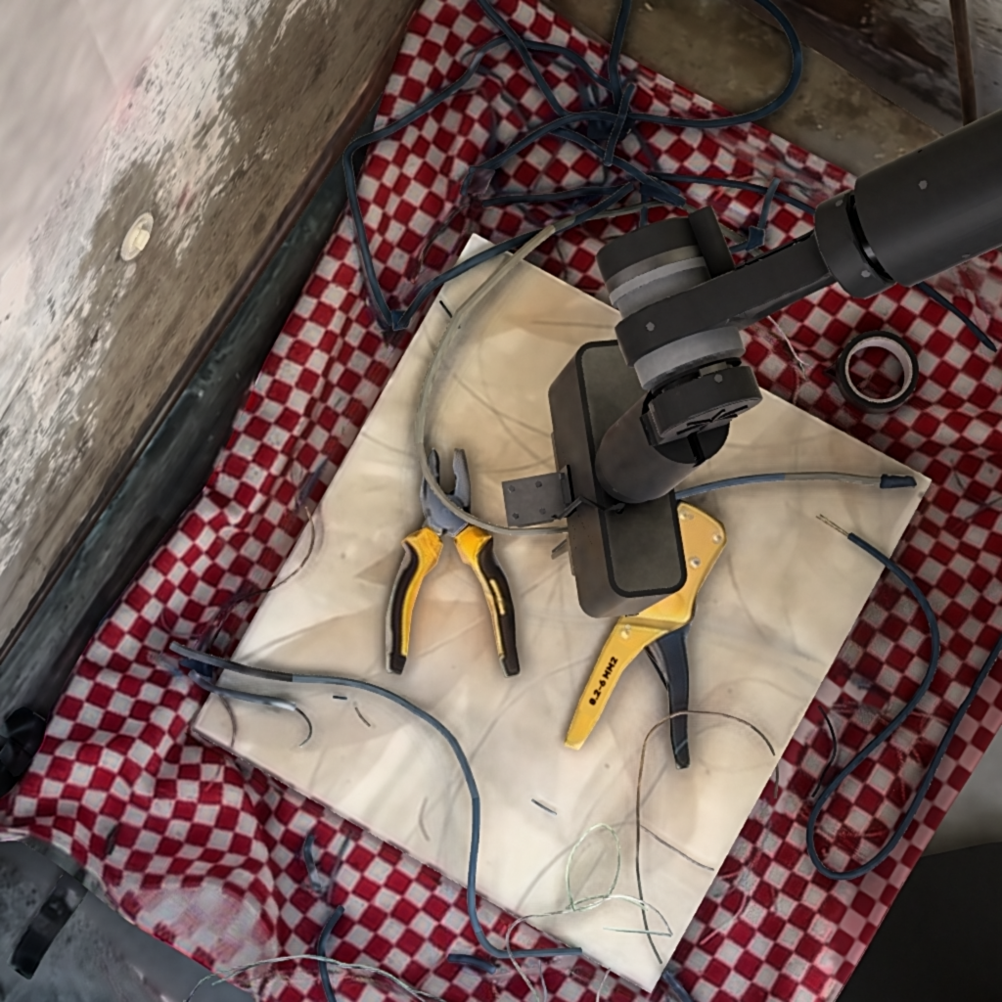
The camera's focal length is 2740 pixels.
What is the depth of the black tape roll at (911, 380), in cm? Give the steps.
Real size ≈ 5.3 cm
Edge pixels: (846, 402), (906, 342)
Size in the image = √((906 − 846)² + (402 − 342)²) = 85 px
Depth = focal length × real size ÷ size in the image = 2740 × 5.3 ÷ 85 = 170.8 cm
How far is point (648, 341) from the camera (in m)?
1.38
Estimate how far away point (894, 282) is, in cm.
134.7
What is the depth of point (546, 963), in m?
1.68
